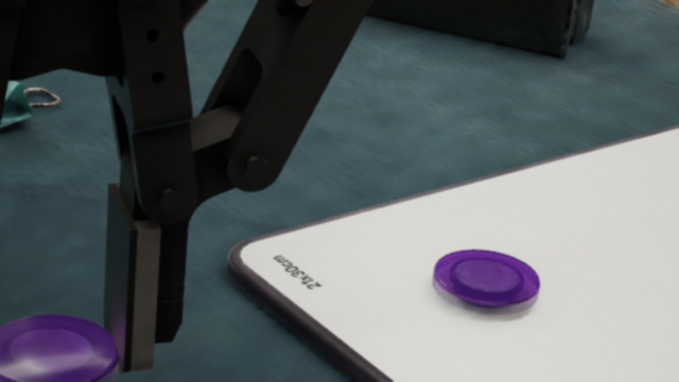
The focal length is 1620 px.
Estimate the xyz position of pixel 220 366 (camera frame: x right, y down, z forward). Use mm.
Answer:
(-31, 46, 422)

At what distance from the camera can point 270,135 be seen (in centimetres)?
33.6

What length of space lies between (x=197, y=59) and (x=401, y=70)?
0.077 metres

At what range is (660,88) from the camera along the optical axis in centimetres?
62.4

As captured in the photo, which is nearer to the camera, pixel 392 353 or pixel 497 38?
pixel 392 353

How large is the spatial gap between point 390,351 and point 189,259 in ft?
0.251

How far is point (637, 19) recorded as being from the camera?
692 millimetres

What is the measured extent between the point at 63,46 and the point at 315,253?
0.552ft

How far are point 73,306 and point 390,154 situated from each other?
0.146 metres

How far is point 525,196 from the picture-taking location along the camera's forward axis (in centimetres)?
51.5

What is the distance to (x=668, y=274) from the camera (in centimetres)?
47.7

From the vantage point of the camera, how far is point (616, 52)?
0.654 m

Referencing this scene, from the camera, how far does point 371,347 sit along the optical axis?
426 mm

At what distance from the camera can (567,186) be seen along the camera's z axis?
0.524 meters

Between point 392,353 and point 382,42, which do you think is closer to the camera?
point 392,353

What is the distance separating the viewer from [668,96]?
618 mm

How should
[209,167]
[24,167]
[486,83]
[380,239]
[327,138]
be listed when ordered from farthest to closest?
[486,83] > [327,138] > [24,167] > [380,239] > [209,167]

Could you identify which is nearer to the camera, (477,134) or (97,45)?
(97,45)

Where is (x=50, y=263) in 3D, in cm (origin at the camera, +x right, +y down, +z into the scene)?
(-8.2, 2.1, 46.1)

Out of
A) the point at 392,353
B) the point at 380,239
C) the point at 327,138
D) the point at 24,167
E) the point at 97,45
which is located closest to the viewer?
the point at 97,45

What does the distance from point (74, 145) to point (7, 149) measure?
0.071 feet

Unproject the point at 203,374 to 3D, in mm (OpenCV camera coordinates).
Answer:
(-35, 47, 418)
